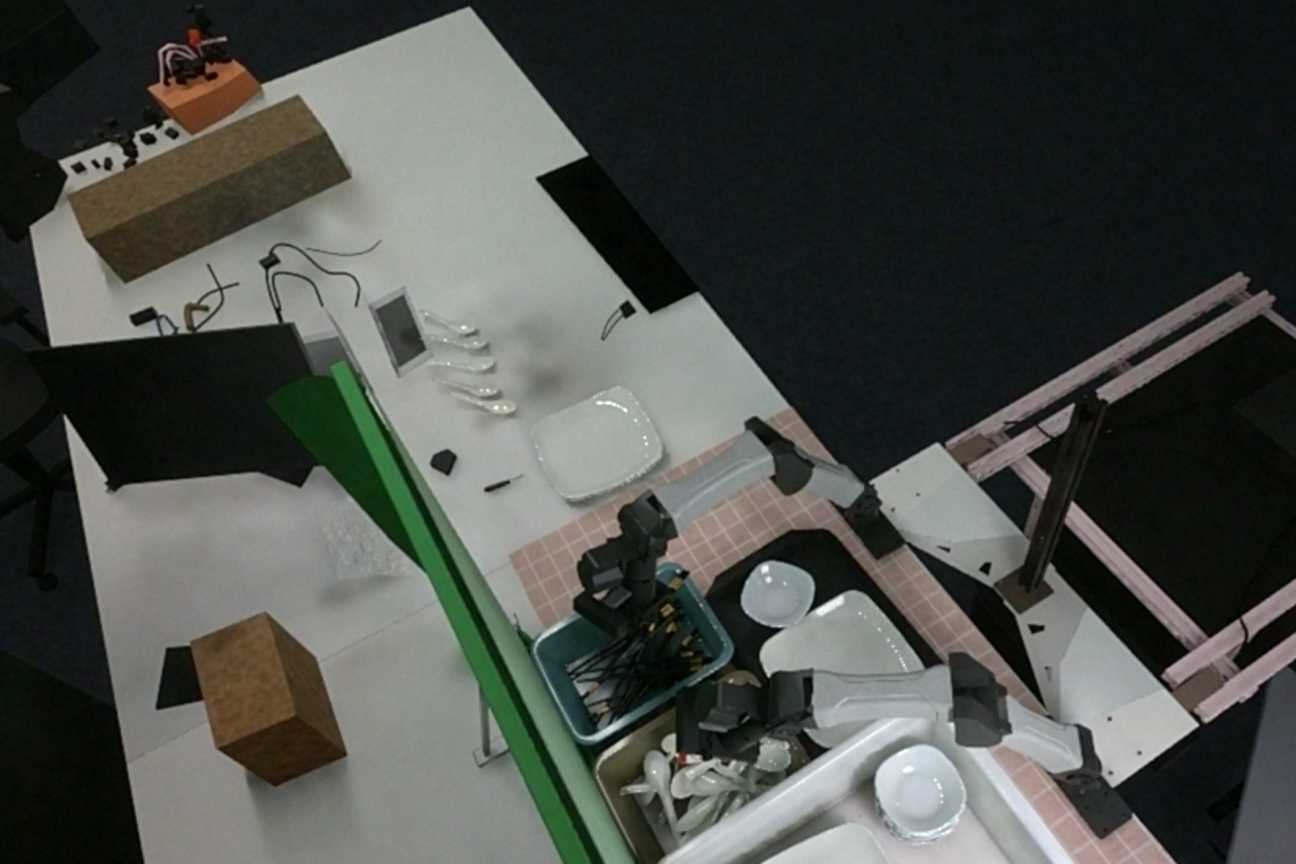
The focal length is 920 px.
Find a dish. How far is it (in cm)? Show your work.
Location: (789, 604)
Edges: (746, 584), (810, 605)
Size in pixels = √((810 - 746)² + (605 - 584)²) = 67 px
Physical size ≈ 12.7 cm
Depth = focal length · physical size / size in pixels = 920 · 12.7 / 67 = 174.4 cm
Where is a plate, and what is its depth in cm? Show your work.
Location: (610, 448)
Edges: (543, 468), (650, 421)
Size in pixels = √((650 - 543)² + (468 - 421)²) = 117 px
Physical size ≈ 24.1 cm
Depth = focal length · physical size / size in pixels = 920 · 24.1 / 117 = 189.5 cm
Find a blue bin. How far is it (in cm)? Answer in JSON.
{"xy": [564, 638], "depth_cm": 163.6}
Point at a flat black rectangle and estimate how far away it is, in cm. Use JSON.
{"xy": [597, 205], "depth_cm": 236.3}
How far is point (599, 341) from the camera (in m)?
2.12
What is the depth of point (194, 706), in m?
1.70
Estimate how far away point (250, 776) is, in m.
1.61
